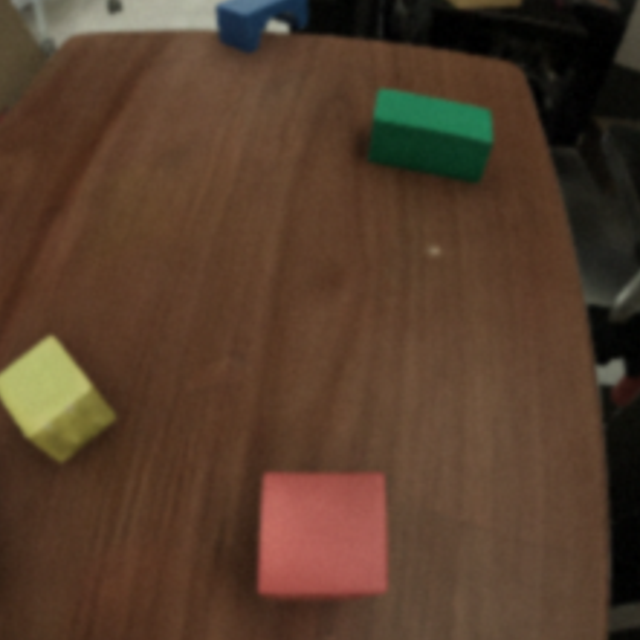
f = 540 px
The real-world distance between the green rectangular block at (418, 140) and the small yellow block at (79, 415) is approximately 0.193 m.
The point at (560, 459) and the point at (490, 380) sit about 0.042 m from each other.
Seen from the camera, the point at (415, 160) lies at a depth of 0.258 m.
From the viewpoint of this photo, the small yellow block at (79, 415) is 0.167 m away.
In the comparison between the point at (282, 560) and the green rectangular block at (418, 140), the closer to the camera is the point at (282, 560).
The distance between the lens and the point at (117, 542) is 0.165 m.
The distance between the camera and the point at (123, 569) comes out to 0.161 m.
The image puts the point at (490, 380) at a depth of 0.206 m.
